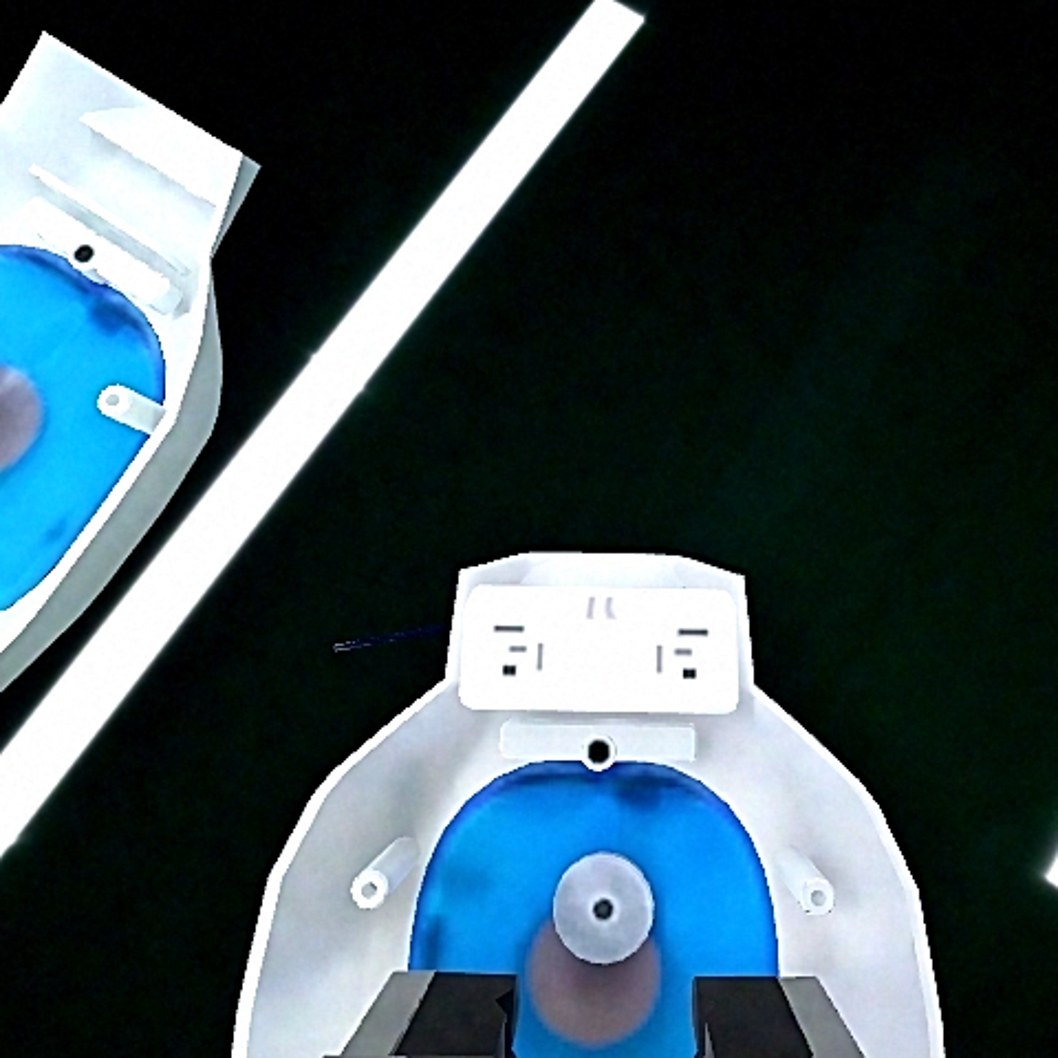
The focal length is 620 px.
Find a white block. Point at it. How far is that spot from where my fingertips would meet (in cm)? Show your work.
Where the fingertips would meet: at (604, 1031), depth: about 7.6 cm
White block: at (633, 646), depth: about 9.2 cm
Forward = object depth - fingertip depth = 9.2 - 7.6 = 1.6 cm
Right of the fingertips: about 0.4 cm
Down from the fingertips: about -4.4 cm
Distance = sqrt(forward^2 + right^2 + down^2) = sqrt(1.6^2 + 0.4^2 + (-4.4)^2) = 4.7 cm
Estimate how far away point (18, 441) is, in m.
0.112
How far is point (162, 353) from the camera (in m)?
0.114
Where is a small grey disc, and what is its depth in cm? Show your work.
Position in the image: (587, 900)
Opposite edges: (553, 907), (651, 907)
Size in the image = 651 - 553 = 98 px
True size: about 1.5 cm
Distance = focal length * true size / size in the image = 620 * 1.5 / 98 = 9.5 cm
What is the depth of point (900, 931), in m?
0.086
